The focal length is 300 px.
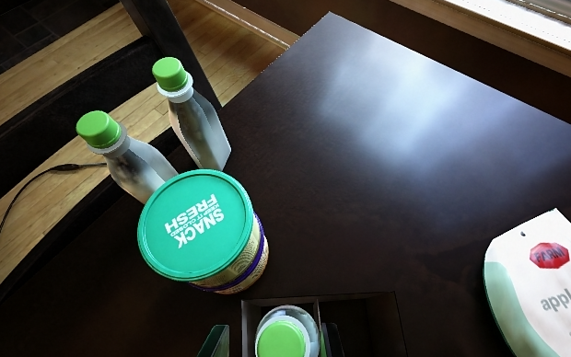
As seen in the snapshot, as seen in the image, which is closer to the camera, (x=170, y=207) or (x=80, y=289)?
(x=170, y=207)

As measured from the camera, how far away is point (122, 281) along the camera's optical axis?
0.342 meters

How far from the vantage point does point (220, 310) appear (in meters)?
0.324

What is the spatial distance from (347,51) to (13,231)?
4.514 ft

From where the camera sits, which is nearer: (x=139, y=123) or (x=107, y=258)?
(x=107, y=258)

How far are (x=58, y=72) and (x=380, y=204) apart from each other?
5.930 ft

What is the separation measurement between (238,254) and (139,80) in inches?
10.79

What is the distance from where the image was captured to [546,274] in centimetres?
29.5

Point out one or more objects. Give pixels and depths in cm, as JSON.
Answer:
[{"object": "cable", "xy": [69, 168], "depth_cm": 125.8}, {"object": "bottle", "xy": [290, 332], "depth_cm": 16.4}]

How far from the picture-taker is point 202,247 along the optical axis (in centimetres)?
22.5

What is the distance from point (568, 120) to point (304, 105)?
3.254 feet

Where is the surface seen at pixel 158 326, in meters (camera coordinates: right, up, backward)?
(-0.129, -0.151, -0.321)

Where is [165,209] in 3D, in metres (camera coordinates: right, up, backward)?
(-0.094, -0.024, -0.240)

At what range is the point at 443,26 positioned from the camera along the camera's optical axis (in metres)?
0.944

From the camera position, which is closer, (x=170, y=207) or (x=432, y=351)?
(x=170, y=207)

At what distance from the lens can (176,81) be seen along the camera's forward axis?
258 millimetres

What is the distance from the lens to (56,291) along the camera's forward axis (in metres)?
0.342

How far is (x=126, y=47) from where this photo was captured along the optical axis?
1.157 feet
